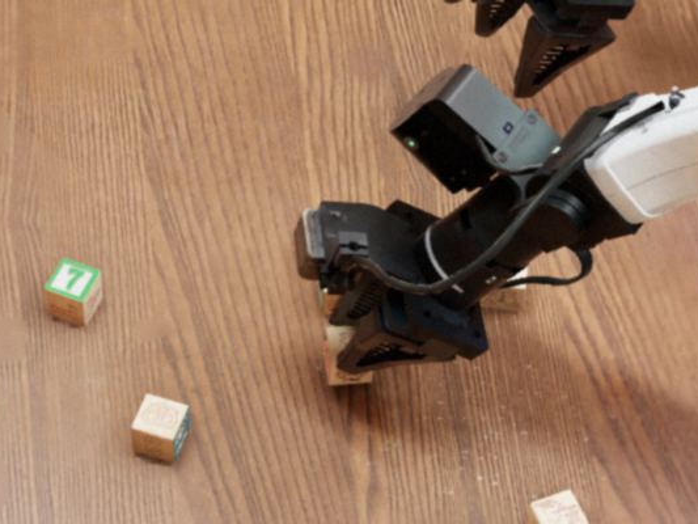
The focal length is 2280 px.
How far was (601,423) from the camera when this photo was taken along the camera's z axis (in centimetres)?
155.2

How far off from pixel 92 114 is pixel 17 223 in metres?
0.11

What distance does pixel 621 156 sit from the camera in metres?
1.30

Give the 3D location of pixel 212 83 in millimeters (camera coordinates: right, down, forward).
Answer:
(-103, -136, 1727)

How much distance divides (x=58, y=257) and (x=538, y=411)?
36.0 cm

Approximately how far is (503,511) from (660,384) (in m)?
0.15

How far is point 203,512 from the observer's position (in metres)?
1.50

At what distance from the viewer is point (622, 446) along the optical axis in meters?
1.54

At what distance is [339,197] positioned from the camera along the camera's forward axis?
1.66 m

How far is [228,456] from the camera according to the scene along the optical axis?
1527 millimetres

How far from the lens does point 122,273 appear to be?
161.7cm

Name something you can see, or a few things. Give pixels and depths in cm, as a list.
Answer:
- wooden cube [166, 434]: 150.0 cm
- green topped cube [71, 299]: 156.5 cm

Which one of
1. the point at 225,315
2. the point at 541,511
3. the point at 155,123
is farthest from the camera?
the point at 155,123

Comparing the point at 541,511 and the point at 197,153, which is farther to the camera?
the point at 197,153

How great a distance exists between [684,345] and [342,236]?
0.31 meters

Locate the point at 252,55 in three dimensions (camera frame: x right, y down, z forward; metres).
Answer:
(-0.074, -0.158, 1.745)

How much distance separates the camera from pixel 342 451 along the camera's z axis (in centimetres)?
153.2

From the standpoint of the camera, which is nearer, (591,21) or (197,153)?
(591,21)
